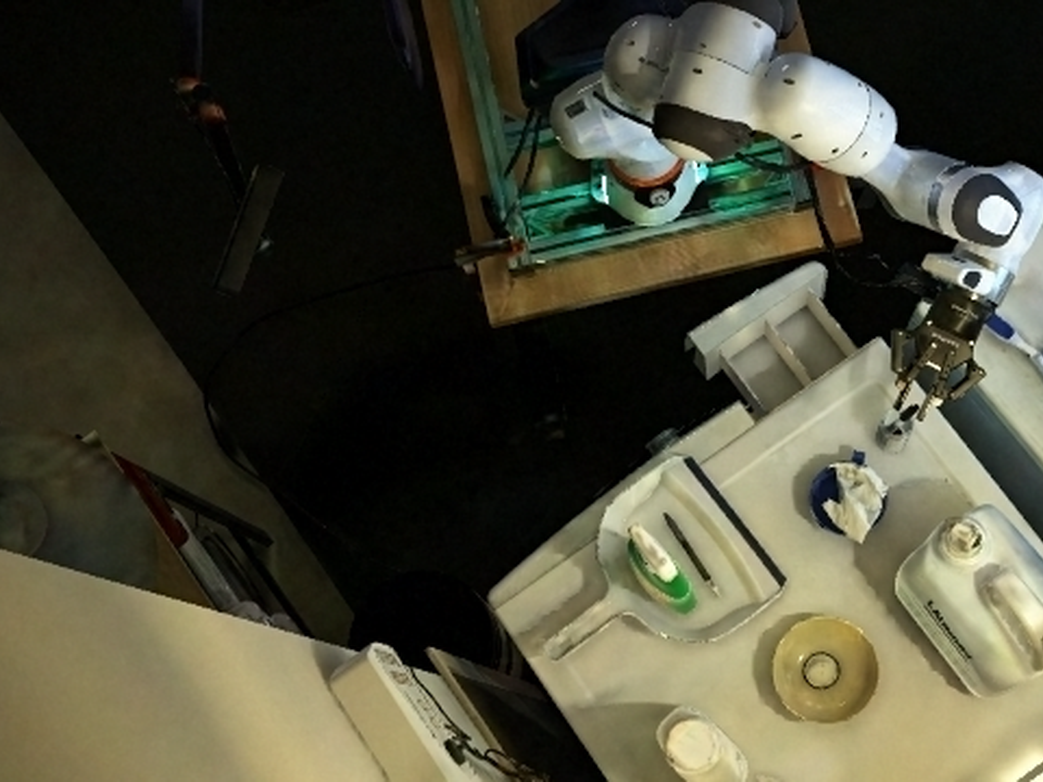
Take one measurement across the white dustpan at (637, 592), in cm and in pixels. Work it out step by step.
Actual size ≈ 33.0 cm
Edge pixels: (551, 660), (738, 515)
Size in the image = √((738 - 551)² + (660 - 515)²) = 237 px
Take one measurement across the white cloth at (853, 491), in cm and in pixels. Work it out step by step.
Actual size ≈ 9.3 cm
Edge pixels: (841, 529), (862, 465)
Size in the image = √((862 - 841)² + (529 - 465)²) = 67 px
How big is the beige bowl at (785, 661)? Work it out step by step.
Actual size ≈ 14.4 cm
Edge pixels: (825, 616), (825, 724)
Size in the image = 724 - 616 = 108 px
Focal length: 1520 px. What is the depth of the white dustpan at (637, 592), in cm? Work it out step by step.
Depth = focal length · actual size / size in the image = 1520 · 33.0 / 237 = 211.6 cm
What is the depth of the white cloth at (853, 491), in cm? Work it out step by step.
Depth = focal length · actual size / size in the image = 1520 · 9.3 / 67 = 211.0 cm
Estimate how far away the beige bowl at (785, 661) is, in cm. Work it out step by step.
Depth = focal length · actual size / size in the image = 1520 · 14.4 / 108 = 202.7 cm
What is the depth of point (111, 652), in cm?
99.8
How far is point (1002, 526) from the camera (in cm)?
195.3
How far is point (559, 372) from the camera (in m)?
3.287
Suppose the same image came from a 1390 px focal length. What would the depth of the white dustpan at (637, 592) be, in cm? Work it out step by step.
Depth = focal length · actual size / size in the image = 1390 · 33.0 / 237 = 193.5 cm
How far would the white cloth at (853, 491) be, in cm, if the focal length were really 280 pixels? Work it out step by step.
Depth = focal length · actual size / size in the image = 280 · 9.3 / 67 = 38.9 cm
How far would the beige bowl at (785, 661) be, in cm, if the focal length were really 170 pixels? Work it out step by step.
Depth = focal length · actual size / size in the image = 170 · 14.4 / 108 = 22.7 cm
